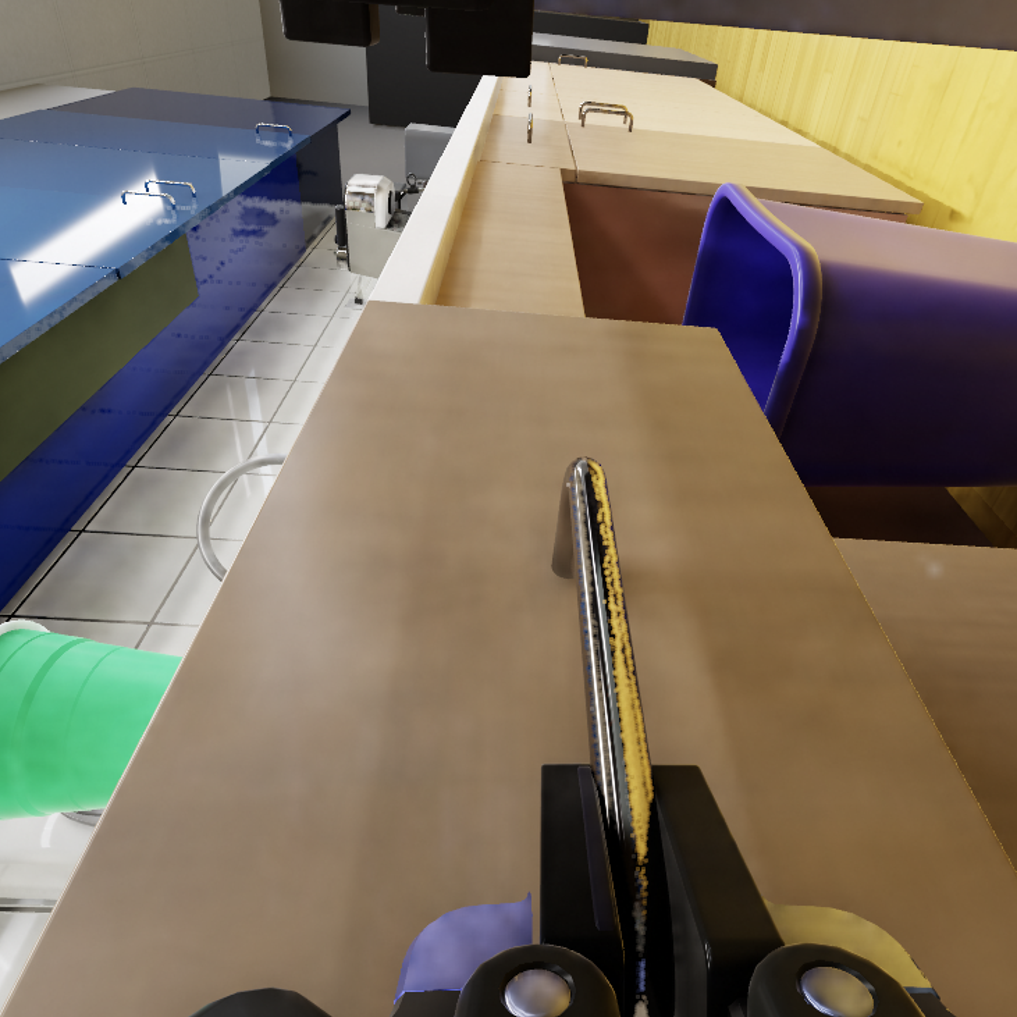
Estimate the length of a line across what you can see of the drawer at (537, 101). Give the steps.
Real size ≈ 15.0 cm
Edge pixels: (498, 98), (559, 104)
Size in the image = sqrt((559 - 498)^2 + (104 - 98)^2) = 61 px
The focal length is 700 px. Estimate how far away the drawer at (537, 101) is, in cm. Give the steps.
Depth = focal length * real size / size in the image = 700 * 15.0 / 61 = 172.1 cm
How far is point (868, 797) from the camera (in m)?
0.128
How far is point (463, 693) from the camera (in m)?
0.138
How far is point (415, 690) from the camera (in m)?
0.138
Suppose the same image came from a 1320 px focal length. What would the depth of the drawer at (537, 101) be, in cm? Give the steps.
Depth = focal length * real size / size in the image = 1320 * 15.0 / 61 = 324.6 cm
